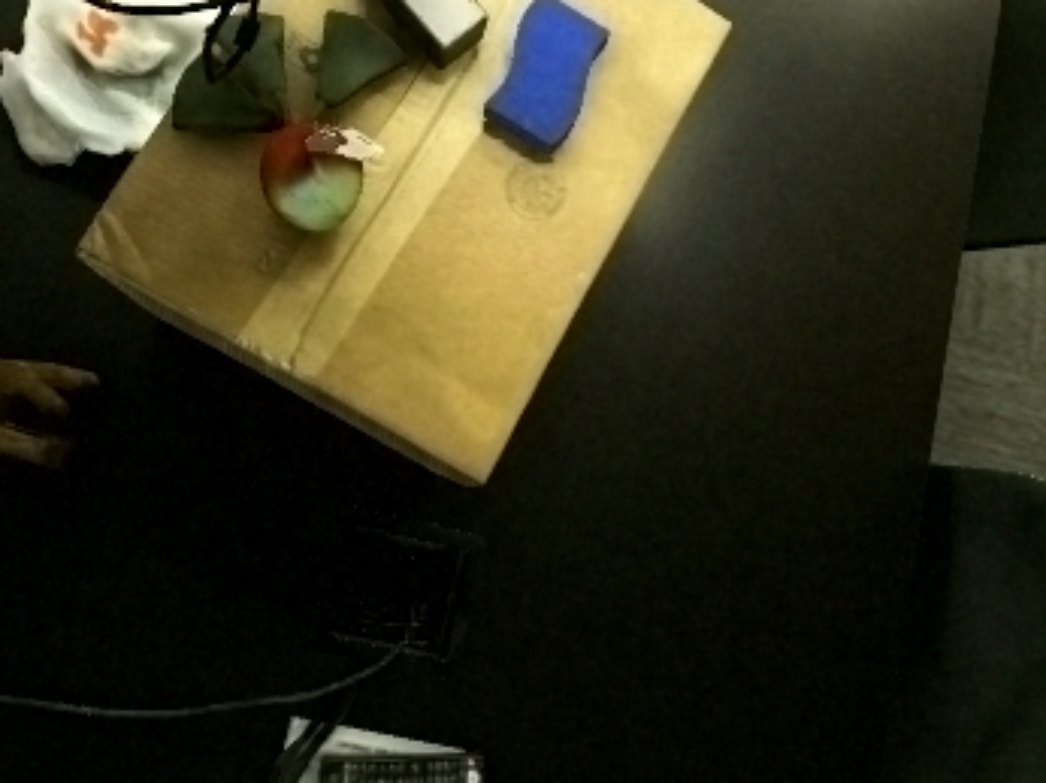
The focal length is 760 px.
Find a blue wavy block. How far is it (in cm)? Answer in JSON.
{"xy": [551, 37], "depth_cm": 61.8}
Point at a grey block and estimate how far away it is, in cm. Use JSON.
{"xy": [439, 34], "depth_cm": 59.6}
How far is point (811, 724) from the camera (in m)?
0.895
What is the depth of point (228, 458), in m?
0.822
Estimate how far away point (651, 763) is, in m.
0.860
